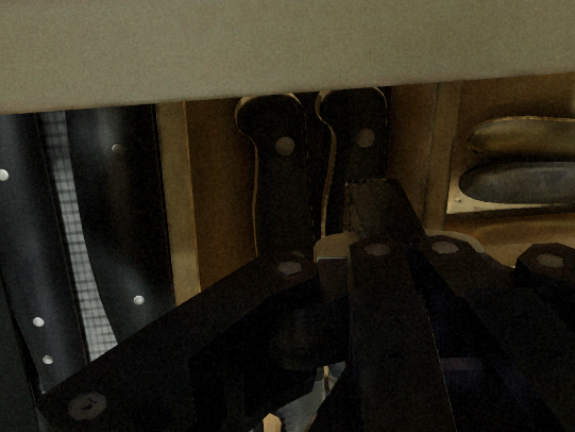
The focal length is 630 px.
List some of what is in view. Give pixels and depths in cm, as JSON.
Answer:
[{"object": "utensil", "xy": [499, 178], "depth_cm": 20.6}]

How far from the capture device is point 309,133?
206 millimetres

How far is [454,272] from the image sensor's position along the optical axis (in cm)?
12.0

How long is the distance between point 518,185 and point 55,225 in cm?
14.9

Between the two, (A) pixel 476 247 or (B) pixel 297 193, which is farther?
(B) pixel 297 193

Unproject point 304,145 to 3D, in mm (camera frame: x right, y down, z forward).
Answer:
(5, -22, 197)

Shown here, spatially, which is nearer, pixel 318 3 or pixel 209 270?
pixel 318 3

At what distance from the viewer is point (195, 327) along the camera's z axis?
0.105m

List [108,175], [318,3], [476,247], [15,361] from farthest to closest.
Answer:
[15,361] > [108,175] > [476,247] > [318,3]

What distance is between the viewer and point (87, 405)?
0.088 m

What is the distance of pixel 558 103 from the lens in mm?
202

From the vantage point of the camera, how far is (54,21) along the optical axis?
9.0 centimetres

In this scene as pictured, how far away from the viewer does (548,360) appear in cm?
9.1

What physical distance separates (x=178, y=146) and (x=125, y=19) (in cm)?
6.7

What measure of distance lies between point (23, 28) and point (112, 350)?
50 millimetres

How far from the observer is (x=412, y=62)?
10.1 cm

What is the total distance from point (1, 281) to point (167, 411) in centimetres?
14.1

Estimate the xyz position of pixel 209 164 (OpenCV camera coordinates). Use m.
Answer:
(-0.025, -0.017, 0.206)
